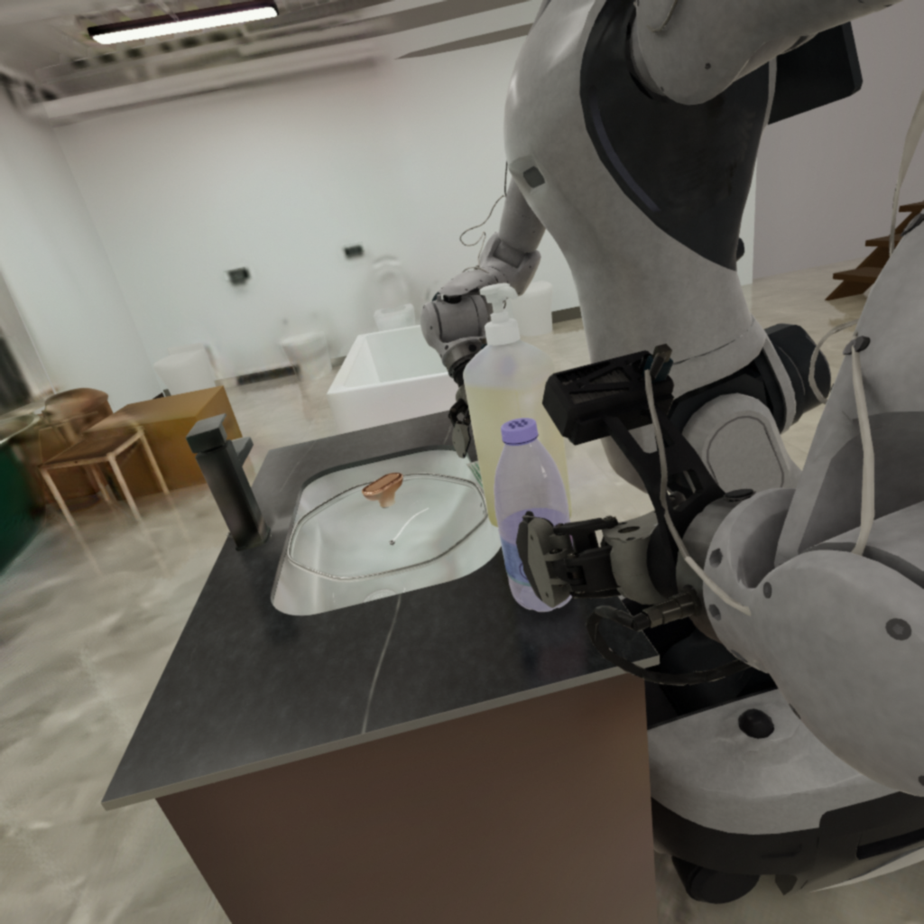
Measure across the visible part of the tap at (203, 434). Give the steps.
Actual size ≈ 5.1 cm
Endpoints: (186, 440), (224, 428)
Size in pixels = √((224 − 186)² + (440 − 428)²) = 40 px
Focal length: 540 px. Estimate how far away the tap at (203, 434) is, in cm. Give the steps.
Distance = focal length × actual size ÷ size in pixels = 540 × 5.1 ÷ 40 = 68.8 cm
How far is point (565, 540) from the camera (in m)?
0.351
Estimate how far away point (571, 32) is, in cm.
53.6
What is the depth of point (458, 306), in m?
0.881
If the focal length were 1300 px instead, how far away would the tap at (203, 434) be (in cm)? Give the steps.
Distance = focal length × actual size ÷ size in pixels = 1300 × 5.1 ÷ 40 = 165.7 cm
